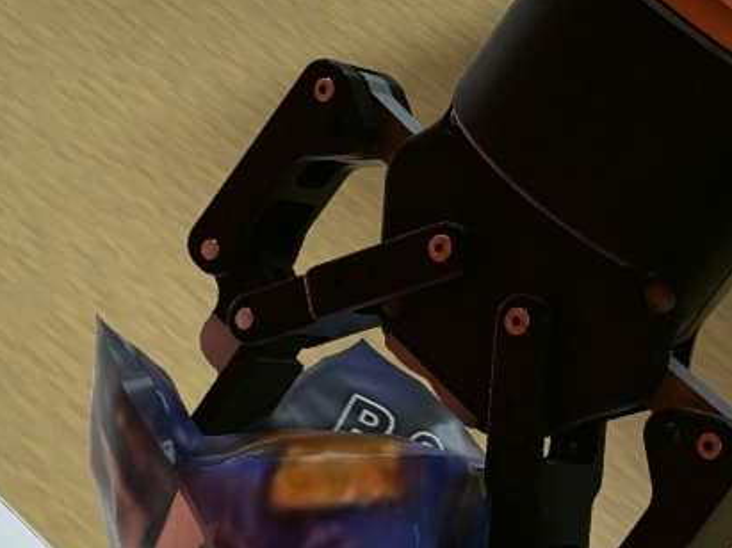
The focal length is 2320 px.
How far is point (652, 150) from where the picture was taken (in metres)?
0.466

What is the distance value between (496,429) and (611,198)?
5.9 centimetres

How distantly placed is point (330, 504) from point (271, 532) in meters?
0.014

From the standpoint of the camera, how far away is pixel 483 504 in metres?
0.522

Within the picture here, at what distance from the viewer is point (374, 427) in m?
0.570

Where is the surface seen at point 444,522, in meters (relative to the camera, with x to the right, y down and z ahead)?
(0.017, 0.054, 0.504)

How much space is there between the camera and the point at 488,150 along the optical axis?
0.480 meters

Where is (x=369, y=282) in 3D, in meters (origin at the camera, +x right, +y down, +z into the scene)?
(0.001, 0.002, 0.517)

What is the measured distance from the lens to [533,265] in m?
0.502

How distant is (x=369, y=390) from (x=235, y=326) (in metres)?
0.057

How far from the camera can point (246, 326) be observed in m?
0.539

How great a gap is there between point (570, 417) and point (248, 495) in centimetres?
7.1

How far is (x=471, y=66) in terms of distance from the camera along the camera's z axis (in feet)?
1.634

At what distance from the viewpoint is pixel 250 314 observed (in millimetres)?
539

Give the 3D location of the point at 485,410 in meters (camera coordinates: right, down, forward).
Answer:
(0.026, 0.030, 0.507)

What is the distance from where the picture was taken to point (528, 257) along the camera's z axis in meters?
0.503
